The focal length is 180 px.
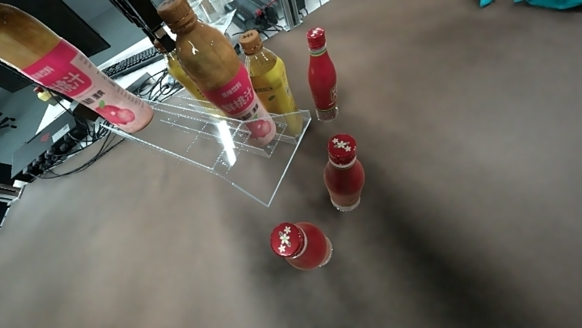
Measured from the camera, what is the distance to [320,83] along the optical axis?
0.324 metres

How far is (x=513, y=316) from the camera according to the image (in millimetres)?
218

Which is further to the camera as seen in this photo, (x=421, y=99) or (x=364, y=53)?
(x=364, y=53)

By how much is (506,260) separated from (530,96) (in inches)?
11.59

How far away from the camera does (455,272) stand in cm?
24.9

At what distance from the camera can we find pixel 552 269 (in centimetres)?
22.6

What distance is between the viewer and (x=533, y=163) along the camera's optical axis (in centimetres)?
27.9

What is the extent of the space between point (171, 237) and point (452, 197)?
0.538m

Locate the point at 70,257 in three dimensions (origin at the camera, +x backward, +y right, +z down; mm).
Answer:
(-452, -546, 232)

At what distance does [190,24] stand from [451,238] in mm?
421

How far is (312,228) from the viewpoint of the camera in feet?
0.671

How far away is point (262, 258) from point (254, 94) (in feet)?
0.908

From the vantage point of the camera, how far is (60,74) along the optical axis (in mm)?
237

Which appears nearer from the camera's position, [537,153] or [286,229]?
[286,229]

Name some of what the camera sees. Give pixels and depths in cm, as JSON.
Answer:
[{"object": "peach drink bottle", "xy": [22, 37], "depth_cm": 20.7}, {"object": "clear acrylic shelf", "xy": [186, 119], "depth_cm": 31.7}, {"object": "red bottle", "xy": [348, 190], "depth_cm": 22.3}]

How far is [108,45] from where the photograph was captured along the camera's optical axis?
27.48 inches

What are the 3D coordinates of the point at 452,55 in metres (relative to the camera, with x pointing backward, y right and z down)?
(-0.408, 0.361, -0.244)

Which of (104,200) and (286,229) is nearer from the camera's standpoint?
(286,229)
